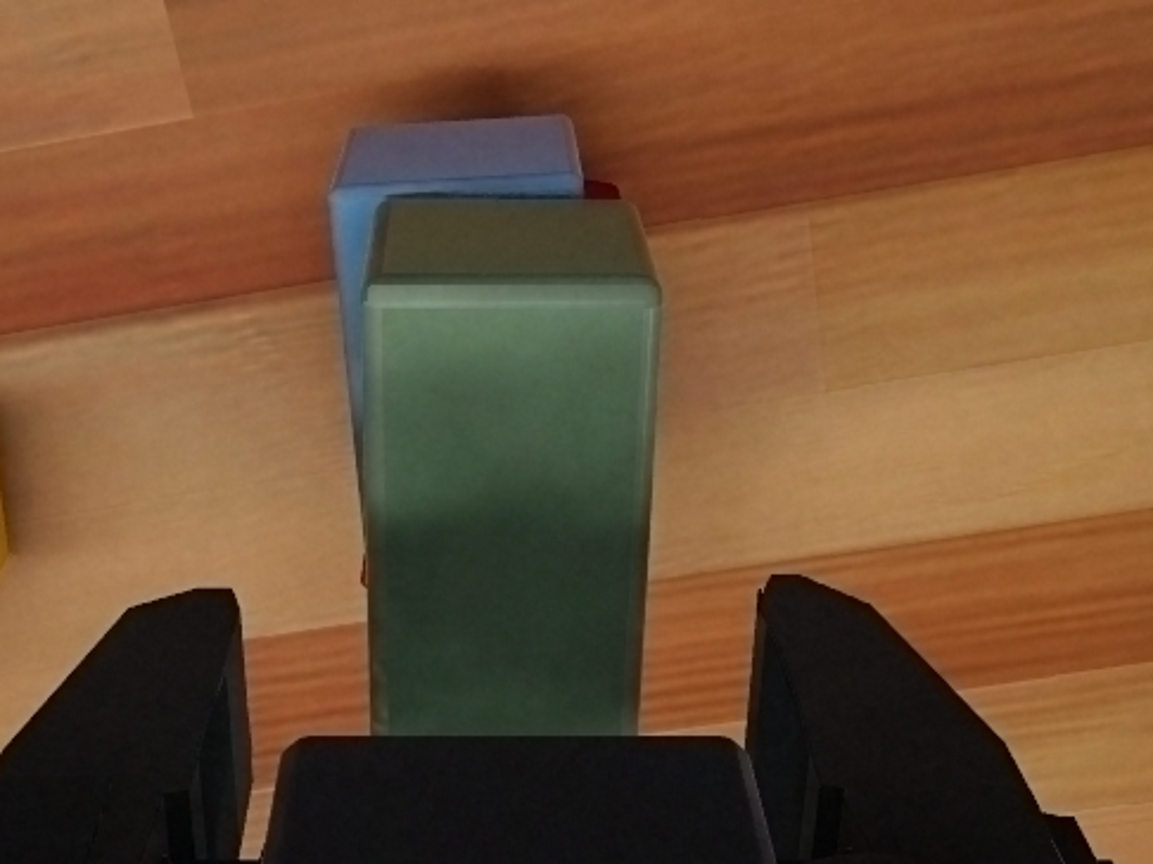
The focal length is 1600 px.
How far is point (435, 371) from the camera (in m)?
0.158
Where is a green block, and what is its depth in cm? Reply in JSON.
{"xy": [451, 300], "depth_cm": 15.5}
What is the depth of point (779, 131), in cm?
23.7
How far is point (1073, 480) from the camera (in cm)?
26.1
